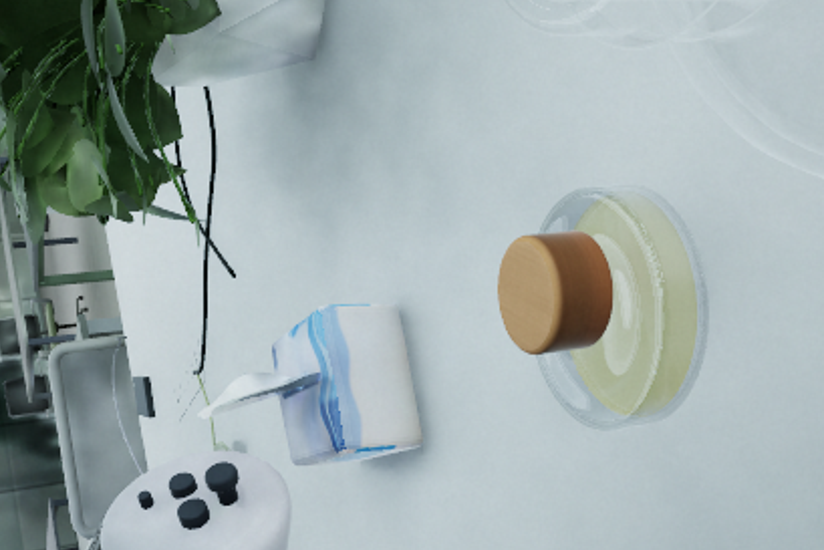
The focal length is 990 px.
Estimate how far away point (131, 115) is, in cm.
65.1
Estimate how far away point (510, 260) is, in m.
0.412
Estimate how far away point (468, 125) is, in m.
0.537
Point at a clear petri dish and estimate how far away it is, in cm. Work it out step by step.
Position in the image: (659, 307)
Opposite edges: (622, 183), (622, 429)
Apparent size = 429 - 183 = 246 px
Physical size ≈ 9.9 cm
Distance = focal length · physical size / apparent size = 990 · 9.9 / 246 = 39.8 cm
